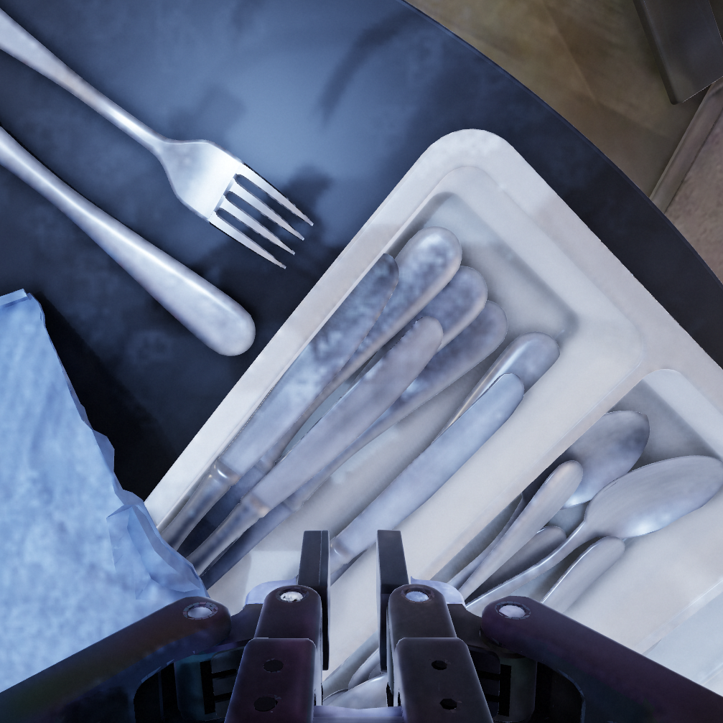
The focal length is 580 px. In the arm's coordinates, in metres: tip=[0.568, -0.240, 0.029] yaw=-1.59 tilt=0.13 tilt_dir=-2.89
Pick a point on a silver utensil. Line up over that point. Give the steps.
Silver utensil: pixel (602, 548)
Where the gripper would land: (344, 457)
Error right in the image ≈ 0.115 m
Error up in the image ≈ -0.044 m
Image right, in the arm's axes = (cos(yaw), sin(yaw)) = (cos(-1.59), sin(-1.59)) = (-0.019, -1.000)
Image up, in the arm's axes = (-sin(yaw), cos(yaw)) = (1.000, -0.019)
Move = error right × image right + error up × image up = 0.115 × (-0.019, -1.000) + (-0.044) × (1.000, -0.019) = (-0.046, -0.114) m
New position = tip + move = (0.568, -0.240) + (-0.046, -0.114) = (0.522, -0.354) m
Distance to move = √((-0.046)² + (-0.114)²) = 0.123 m
Lined up to begin with (within 0.02 m)? 0.123 ≥ 0.02, so no
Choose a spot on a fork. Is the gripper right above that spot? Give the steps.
Fork: pixel (209, 184)
Where the gripper would land: (344, 457)
Error right in the image ≈ -0.048 m
Error up in the image ≈ 0.104 m
Image right, in the arm's axes = (cos(yaw), sin(yaw)) = (cos(-1.59), sin(-1.59)) = (-0.019, -1.000)
Image up, in the arm's axes = (-sin(yaw), cos(yaw)) = (1.000, -0.019)
Move = error right × image right + error up × image up = -0.048 × (-0.019, -1.000) + 0.104 × (1.000, -0.019) = (0.105, 0.046) m
New position = tip + move = (0.568, -0.240) + (0.105, 0.046) = (0.673, -0.194) m
Distance to move = √(0.105² + 0.046²) = 0.115 m
Lined up (within 0.02 m)? 0.115 ≥ 0.02, so no
